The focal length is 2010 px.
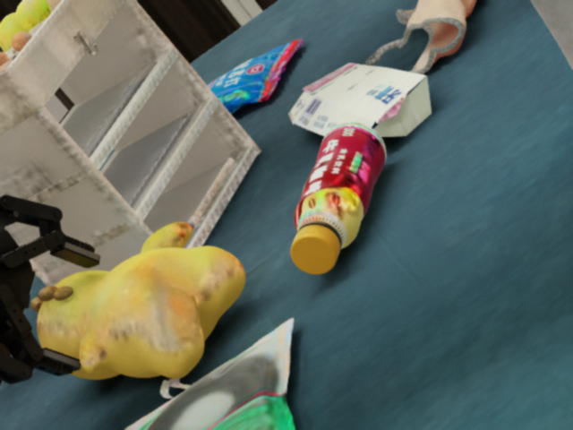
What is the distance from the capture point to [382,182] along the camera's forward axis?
5.486ft

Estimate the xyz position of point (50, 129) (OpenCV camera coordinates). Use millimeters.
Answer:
(-205, -74, 1751)

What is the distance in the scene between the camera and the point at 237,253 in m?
1.766

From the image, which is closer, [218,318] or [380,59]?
[218,318]

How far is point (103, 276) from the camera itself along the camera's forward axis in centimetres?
167.4

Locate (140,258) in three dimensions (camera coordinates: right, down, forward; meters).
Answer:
(-0.118, 0.035, 1.618)

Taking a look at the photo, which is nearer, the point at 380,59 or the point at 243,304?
the point at 243,304

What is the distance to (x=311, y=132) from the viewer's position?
6.254ft

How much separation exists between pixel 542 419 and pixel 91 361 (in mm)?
515

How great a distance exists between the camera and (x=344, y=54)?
204.1 centimetres

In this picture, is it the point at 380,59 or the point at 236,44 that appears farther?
the point at 236,44

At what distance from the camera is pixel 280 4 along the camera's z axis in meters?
2.373

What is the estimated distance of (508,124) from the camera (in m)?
1.591

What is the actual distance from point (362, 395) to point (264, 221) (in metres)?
0.441

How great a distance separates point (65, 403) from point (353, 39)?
0.535m

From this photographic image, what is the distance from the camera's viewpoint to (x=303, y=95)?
1907 millimetres

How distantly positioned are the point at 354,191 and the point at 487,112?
13.5 cm
